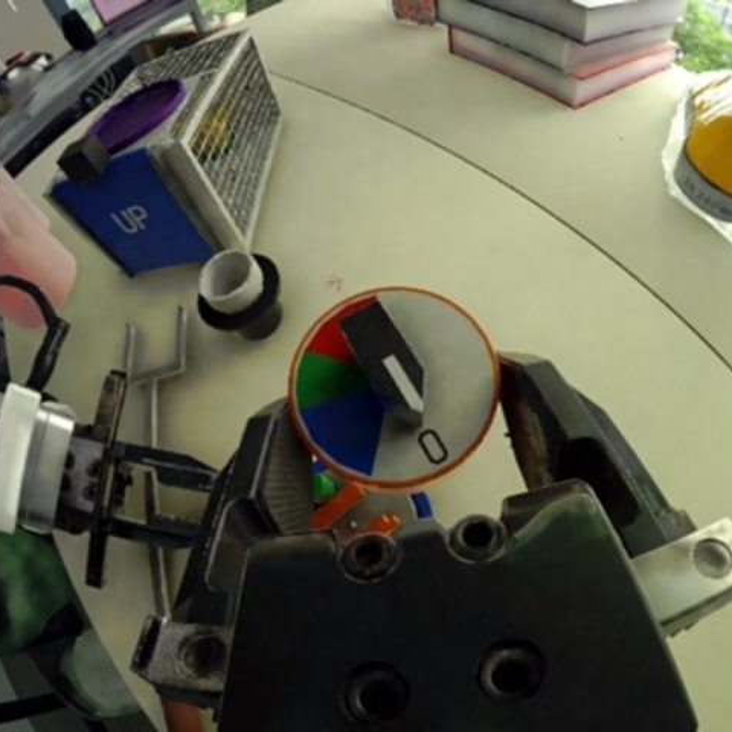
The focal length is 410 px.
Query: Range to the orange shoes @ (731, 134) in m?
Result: 0.160m
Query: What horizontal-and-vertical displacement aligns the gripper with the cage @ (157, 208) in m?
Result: Left 0.128m, up 0.039m
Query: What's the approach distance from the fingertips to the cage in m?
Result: 0.135m
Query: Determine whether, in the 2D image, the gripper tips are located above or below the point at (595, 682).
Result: Above
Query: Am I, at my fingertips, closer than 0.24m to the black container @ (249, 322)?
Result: Yes
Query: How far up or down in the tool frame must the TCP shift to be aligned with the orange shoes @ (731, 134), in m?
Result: Up 0.117m
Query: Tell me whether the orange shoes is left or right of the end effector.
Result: Right
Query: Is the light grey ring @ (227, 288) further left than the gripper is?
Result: Yes
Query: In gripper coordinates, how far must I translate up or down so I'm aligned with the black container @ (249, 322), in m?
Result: Down 0.019m
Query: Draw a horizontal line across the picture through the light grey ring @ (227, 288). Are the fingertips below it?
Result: Yes
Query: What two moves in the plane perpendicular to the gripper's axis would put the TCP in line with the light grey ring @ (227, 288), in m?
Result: Left 0.083m, down 0.010m
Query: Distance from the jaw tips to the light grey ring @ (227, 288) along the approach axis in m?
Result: 0.120m
